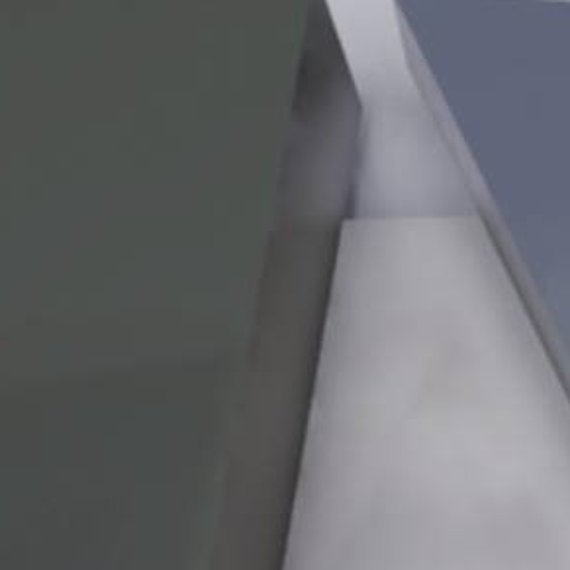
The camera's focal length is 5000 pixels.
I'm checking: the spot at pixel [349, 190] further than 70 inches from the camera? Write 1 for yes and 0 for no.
0
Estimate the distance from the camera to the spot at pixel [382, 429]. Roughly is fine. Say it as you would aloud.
thirty-one inches
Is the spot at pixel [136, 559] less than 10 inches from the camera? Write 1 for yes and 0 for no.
0
